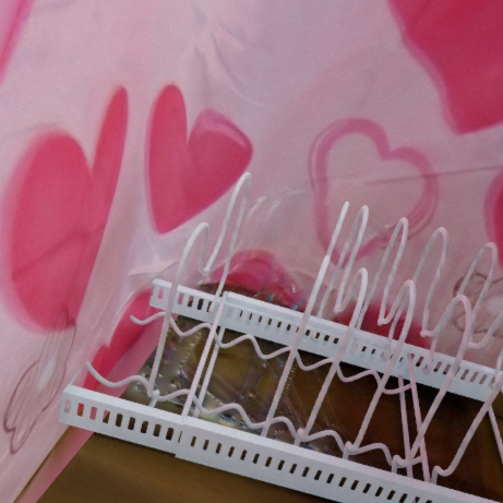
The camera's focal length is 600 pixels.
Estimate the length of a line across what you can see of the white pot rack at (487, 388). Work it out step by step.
Actual size ≈ 22.0 cm
Opposite edges: (315, 495), (382, 258)
Size in the image = √((382 − 315)² + (495 − 258)²) = 246 px
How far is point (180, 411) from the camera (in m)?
0.504
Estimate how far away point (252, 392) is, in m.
0.546
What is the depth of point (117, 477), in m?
0.436
